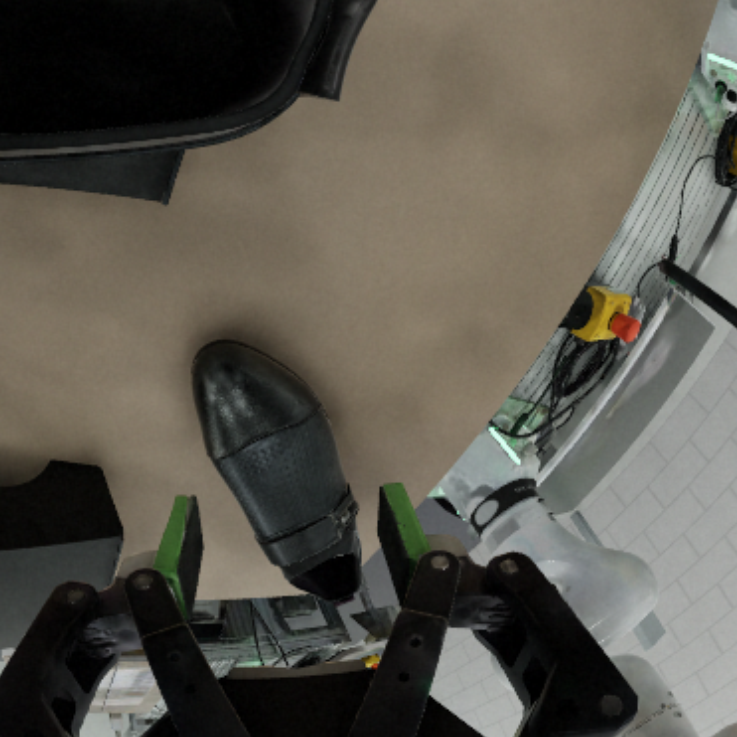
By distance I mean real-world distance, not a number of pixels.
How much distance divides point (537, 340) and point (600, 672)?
37.2 centimetres

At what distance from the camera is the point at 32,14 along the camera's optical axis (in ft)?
0.206

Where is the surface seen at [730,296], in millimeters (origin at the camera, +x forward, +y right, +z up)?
(985, 1035, 194)

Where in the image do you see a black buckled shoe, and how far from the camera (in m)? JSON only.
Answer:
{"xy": [263, 459], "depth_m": 0.287}

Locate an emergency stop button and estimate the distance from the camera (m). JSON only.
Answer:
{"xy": [602, 304], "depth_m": 0.583}

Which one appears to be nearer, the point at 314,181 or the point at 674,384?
the point at 314,181

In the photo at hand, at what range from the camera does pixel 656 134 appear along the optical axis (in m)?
0.320

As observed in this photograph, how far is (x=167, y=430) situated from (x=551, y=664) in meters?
0.294

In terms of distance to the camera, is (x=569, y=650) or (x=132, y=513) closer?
(x=569, y=650)

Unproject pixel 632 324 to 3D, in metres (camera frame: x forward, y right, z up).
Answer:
(0.566, 0.378, 0.060)

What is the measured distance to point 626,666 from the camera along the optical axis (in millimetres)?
387

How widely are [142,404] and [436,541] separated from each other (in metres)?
0.235

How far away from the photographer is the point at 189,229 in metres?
0.224

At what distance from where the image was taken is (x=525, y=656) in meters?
0.093

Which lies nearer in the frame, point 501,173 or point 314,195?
point 314,195

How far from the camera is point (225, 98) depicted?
0.107 metres

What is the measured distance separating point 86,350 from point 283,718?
24.6 cm

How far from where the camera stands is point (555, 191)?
31.4 centimetres

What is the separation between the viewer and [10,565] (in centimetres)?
21.3
